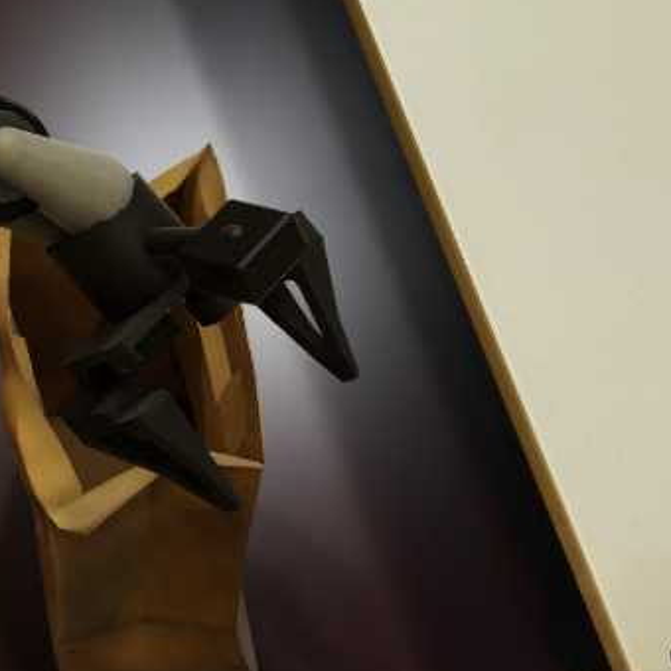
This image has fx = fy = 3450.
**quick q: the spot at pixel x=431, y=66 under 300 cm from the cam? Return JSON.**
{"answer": true}

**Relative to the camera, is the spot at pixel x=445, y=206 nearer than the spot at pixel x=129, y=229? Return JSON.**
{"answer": false}

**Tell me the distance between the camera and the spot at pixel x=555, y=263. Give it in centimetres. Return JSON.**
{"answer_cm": 187}

